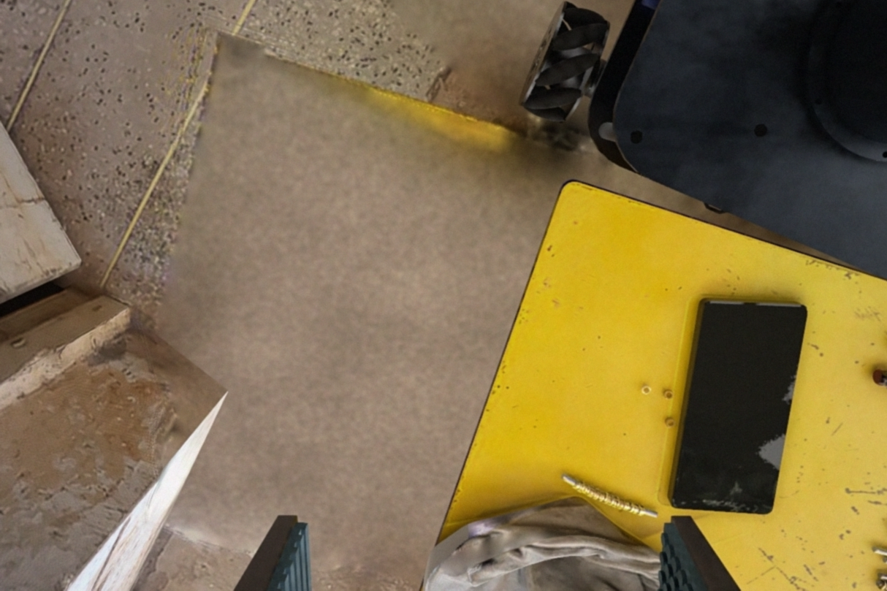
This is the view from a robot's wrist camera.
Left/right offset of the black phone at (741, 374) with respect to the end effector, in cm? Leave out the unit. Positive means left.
-17.3
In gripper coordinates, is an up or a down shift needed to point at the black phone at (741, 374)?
down
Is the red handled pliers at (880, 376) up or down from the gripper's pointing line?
down
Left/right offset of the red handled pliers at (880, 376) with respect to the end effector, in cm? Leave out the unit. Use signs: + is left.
-26.3
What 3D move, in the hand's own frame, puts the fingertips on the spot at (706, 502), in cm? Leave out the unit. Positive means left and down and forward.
-15.8, 15.1, 23.0
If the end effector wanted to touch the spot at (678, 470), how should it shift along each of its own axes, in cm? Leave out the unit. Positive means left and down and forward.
-13.7, 12.6, 23.0
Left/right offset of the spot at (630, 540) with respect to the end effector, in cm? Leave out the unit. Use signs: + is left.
-11.0
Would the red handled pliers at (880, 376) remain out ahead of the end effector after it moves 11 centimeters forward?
Yes.
